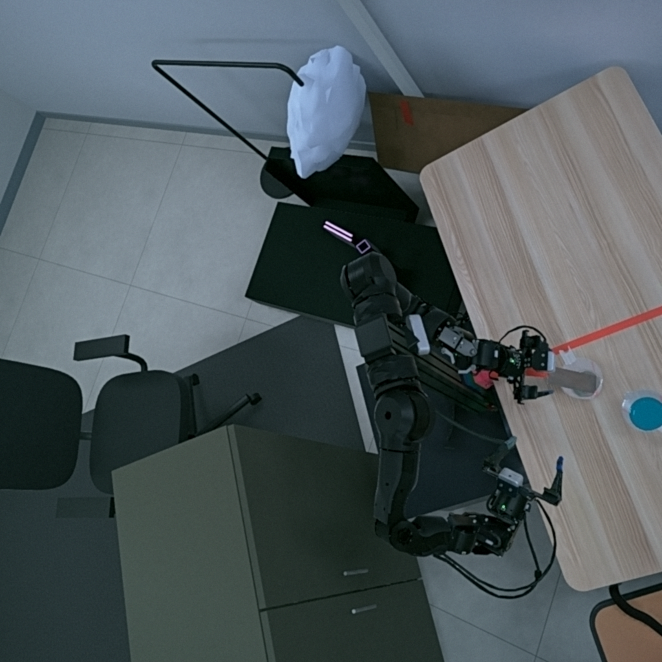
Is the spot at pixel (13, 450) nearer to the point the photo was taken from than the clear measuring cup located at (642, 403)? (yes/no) No
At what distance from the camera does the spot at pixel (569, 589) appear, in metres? 2.20 m
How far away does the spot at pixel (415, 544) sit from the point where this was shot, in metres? 1.26 m
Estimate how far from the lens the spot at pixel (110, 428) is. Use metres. 2.69 m
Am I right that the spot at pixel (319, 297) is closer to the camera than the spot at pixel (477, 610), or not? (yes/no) No
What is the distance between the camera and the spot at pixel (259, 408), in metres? 2.95 m
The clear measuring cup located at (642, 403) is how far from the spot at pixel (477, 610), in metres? 1.15 m
